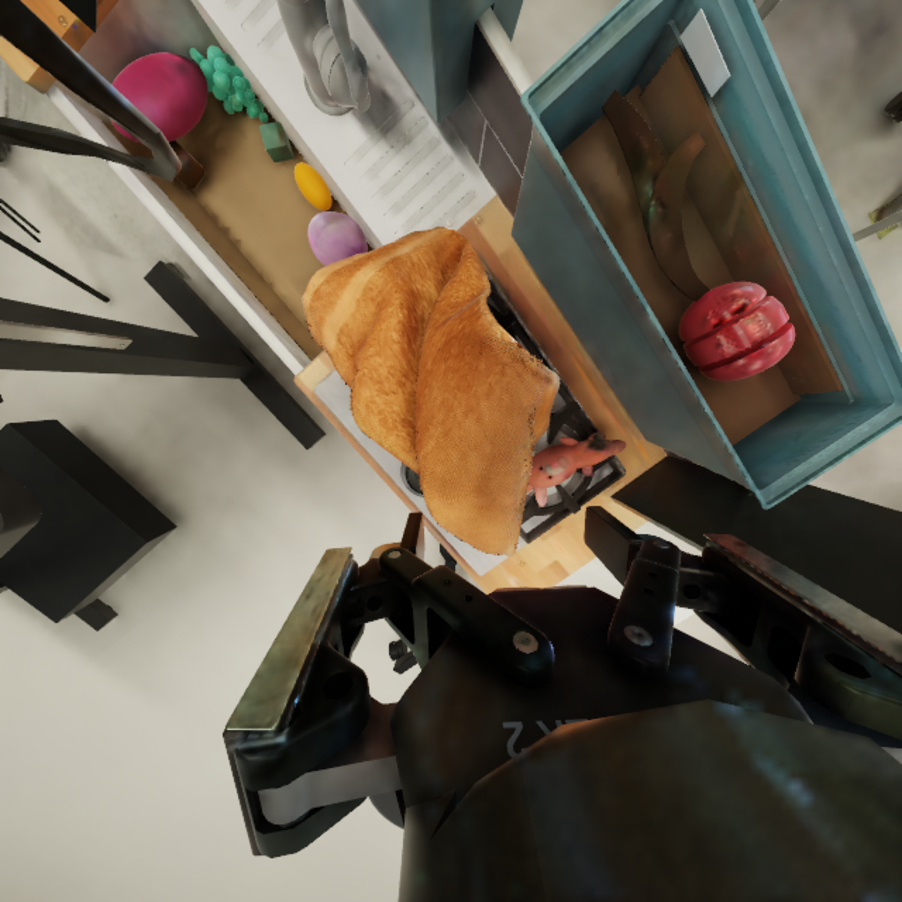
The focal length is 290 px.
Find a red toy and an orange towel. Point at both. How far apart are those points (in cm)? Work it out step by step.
Red toy: pixel (723, 320), depth ≈ 16.2 cm
Orange towel: pixel (436, 391), depth ≈ 17.2 cm
Difference in the image plane ≈ 16.4 cm
Depth difference = 17.2 - 16.2 = 1.0 cm
Straight-line distance = sqrt(difference in the image plane^2 + depth difference^2) = sqrt(16.4^2 + 1.0^2) = 16.4 cm
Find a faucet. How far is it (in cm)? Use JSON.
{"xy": [319, 33], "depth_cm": 21.2}
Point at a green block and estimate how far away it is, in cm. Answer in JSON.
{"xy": [282, 148], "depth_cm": 33.6}
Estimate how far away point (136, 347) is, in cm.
51.7
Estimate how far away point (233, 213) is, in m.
0.358
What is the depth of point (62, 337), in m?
0.308
